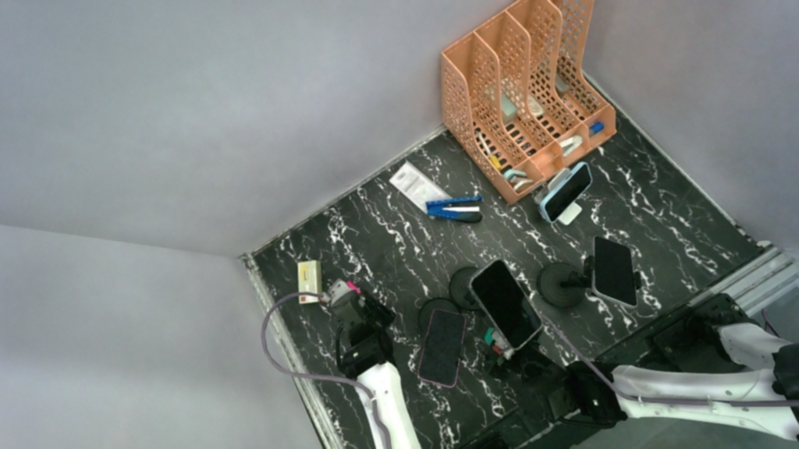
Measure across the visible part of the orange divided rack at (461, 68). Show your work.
Physical size ≈ 42.3 cm
Edges: (490, 18), (582, 156)
Apparent size = √((582 − 490)² + (156 − 18)²) = 166 px
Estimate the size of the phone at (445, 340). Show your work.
Physical size ≈ 14.6 cm
Edges: (435, 384), (452, 312)
Apparent size = √((452 − 435)² + (384 − 312)²) = 74 px
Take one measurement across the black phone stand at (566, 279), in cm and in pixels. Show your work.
Physical size ≈ 10.8 cm
Edges: (563, 262), (572, 307)
Apparent size = √((572 − 563)² + (307 − 262)²) = 46 px
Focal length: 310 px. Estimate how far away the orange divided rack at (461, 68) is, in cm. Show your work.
Distance = focal length × physical size ÷ apparent size = 310 × 42.3 ÷ 166 = 79.0 cm
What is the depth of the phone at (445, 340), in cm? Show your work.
Distance = focal length × physical size ÷ apparent size = 310 × 14.6 ÷ 74 = 61.2 cm
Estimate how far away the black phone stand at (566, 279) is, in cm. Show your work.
Distance = focal length × physical size ÷ apparent size = 310 × 10.8 ÷ 46 = 72.8 cm
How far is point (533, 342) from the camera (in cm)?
64.5
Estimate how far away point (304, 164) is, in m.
0.718
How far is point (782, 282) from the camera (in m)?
0.715
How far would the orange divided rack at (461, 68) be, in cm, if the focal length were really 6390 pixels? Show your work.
Distance = focal length × physical size ÷ apparent size = 6390 × 42.3 ÷ 166 = 1628.3 cm
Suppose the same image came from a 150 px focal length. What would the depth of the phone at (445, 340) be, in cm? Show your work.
Distance = focal length × physical size ÷ apparent size = 150 × 14.6 ÷ 74 = 29.6 cm
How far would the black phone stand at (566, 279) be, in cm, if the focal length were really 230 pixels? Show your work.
Distance = focal length × physical size ÷ apparent size = 230 × 10.8 ÷ 46 = 54.0 cm
